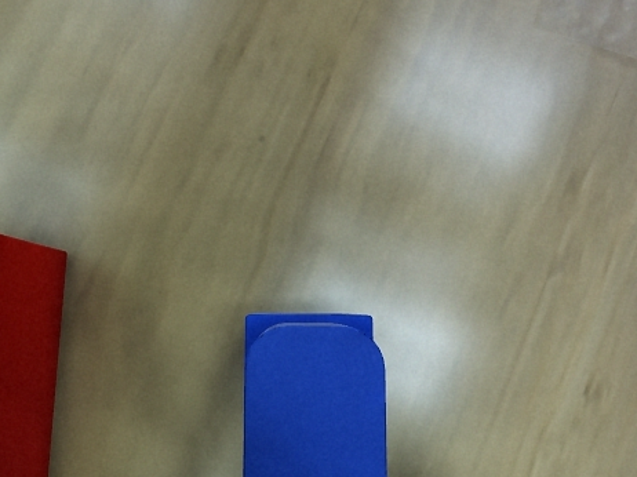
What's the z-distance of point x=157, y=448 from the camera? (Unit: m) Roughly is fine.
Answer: 0.14 m
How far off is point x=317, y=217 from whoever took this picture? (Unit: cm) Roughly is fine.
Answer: 15 cm
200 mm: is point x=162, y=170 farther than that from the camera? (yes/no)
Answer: No
